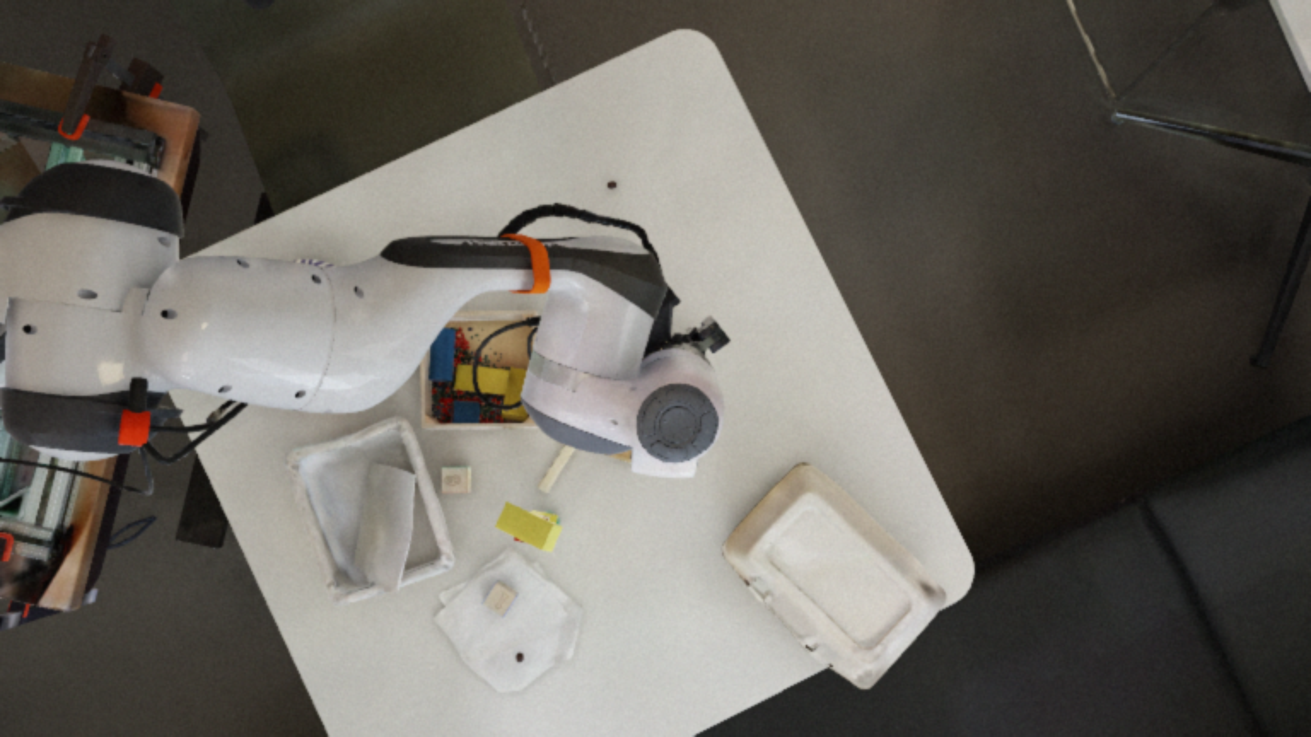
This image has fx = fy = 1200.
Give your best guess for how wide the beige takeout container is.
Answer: 0.5 feet
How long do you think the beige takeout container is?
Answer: 0.8 feet
